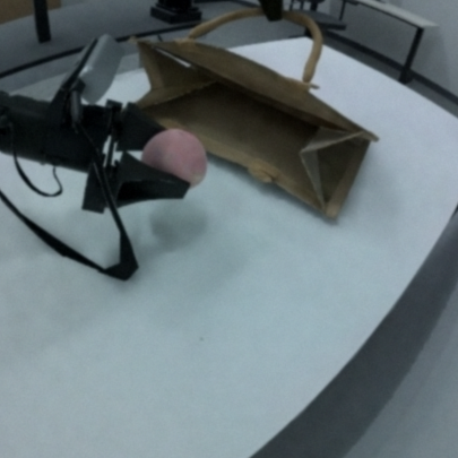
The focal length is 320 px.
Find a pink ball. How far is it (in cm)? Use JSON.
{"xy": [173, 147], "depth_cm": 28.3}
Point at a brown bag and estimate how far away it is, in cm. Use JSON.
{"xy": [257, 137], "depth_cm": 47.6}
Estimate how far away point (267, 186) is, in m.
0.422
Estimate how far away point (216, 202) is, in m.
0.390
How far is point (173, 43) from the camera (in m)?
0.411
